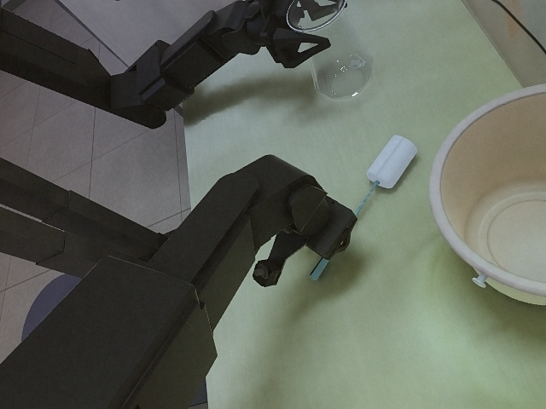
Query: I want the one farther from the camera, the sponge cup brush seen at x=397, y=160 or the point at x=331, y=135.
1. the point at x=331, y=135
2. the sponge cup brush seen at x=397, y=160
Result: 1. the point at x=331, y=135
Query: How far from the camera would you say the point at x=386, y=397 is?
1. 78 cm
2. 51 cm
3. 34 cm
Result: 2. 51 cm
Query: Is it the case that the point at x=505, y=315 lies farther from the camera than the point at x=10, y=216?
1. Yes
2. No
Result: 2. No
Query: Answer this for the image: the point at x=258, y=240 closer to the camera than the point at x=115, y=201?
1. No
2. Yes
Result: 2. Yes
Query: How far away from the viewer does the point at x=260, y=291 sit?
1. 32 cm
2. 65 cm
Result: 2. 65 cm
